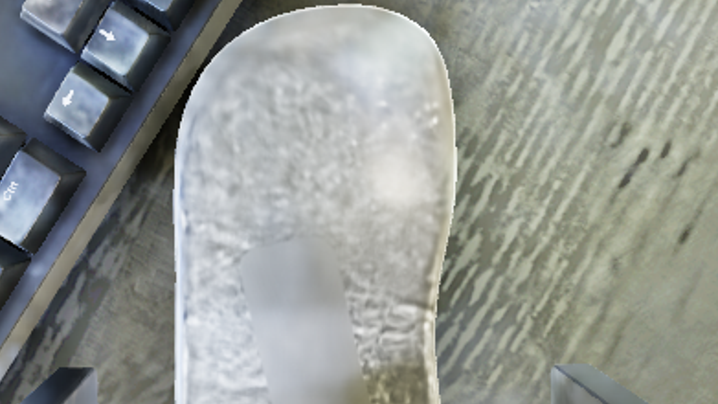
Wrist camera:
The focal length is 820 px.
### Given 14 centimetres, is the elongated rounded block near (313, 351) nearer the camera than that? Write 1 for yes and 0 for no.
0

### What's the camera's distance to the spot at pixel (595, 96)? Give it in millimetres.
Looks like 242 millimetres.

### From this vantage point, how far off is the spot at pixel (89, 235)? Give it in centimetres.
It's roughly 23.6 centimetres from the lens.

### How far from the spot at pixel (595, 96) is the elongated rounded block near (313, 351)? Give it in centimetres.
Approximately 11.2 centimetres.

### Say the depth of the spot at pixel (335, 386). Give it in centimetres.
Close to 19.7 centimetres.

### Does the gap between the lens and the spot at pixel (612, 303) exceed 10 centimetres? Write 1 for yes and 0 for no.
1

